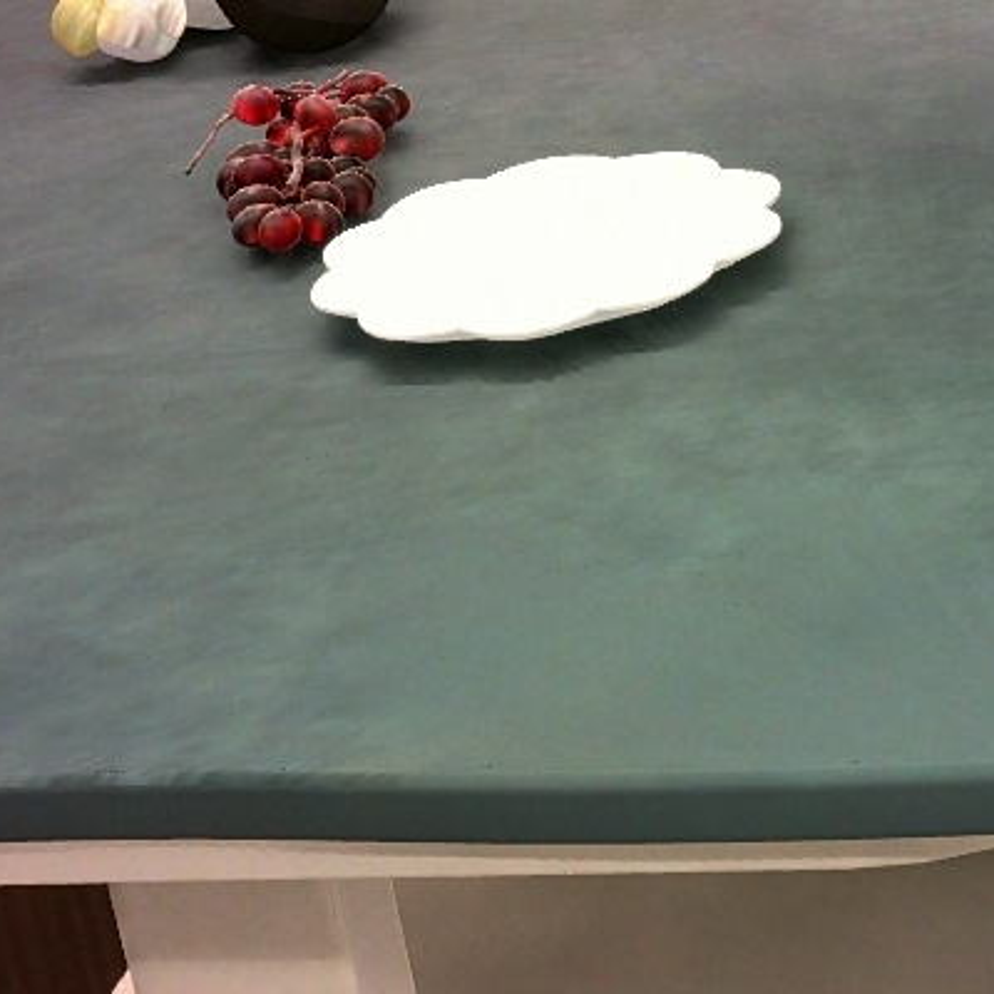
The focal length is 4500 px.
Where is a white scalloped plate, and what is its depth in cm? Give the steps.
Position in the image: (535, 244)
Edge pixels: (313, 304), (780, 190)
Span in pixels = sqrt((780 - 313)^2 + (304 - 190)^2) = 481 px
True span: about 17.4 cm
Distance = focal length * true span / span in pixels = 4500 * 17.4 / 481 = 162.8 cm
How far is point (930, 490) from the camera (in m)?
1.411
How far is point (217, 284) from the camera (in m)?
1.685
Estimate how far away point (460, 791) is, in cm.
128.2
